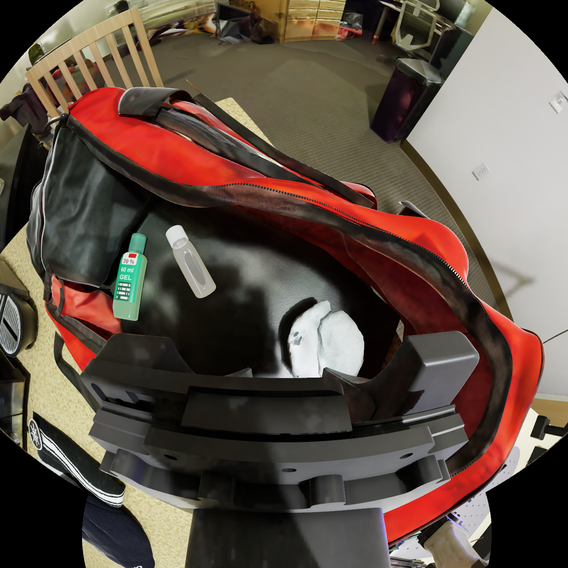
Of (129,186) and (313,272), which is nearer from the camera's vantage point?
(129,186)

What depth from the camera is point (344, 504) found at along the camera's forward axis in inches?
1.18

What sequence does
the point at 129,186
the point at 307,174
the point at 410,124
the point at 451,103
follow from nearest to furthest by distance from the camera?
the point at 307,174, the point at 129,186, the point at 451,103, the point at 410,124

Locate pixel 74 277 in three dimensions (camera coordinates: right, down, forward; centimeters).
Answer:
(-24.5, -0.8, 20.5)

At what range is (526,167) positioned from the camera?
0.685m

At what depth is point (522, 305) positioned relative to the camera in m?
1.055

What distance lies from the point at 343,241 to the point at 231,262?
145mm

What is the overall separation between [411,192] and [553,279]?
113.1 cm

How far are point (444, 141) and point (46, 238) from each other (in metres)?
1.829

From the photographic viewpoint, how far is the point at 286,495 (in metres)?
0.033

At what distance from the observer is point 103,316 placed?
234 mm

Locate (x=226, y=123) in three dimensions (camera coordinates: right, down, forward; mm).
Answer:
(-42, -117, 144)

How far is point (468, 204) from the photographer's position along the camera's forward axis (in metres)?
1.207

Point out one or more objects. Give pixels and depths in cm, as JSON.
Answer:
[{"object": "wooden chair", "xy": [127, 84], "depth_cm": 53.3}, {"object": "small clear bottle", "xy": [188, 269], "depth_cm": 25.8}, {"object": "green bottle", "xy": [129, 274], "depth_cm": 26.1}]

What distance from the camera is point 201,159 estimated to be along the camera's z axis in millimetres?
135

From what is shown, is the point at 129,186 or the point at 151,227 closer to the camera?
the point at 129,186

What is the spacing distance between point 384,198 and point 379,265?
134.6 centimetres

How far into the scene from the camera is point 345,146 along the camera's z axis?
4.649ft
